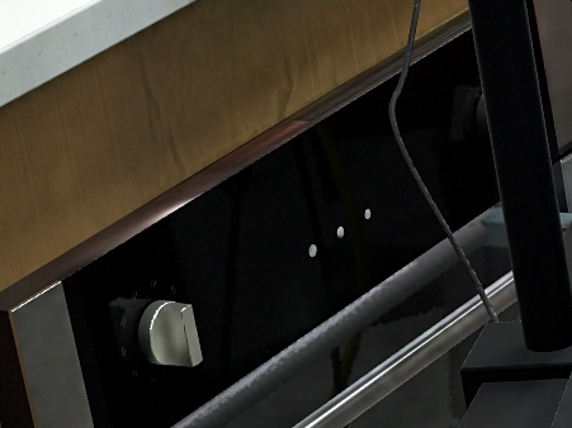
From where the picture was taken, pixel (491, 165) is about 247 cm away.
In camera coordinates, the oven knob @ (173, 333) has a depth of 218 cm.
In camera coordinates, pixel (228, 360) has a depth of 226 cm.
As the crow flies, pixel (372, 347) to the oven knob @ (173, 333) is 23 cm.
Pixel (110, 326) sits 217 cm from the camera.
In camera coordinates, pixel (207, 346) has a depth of 224 cm.
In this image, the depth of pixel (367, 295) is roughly 237 cm.
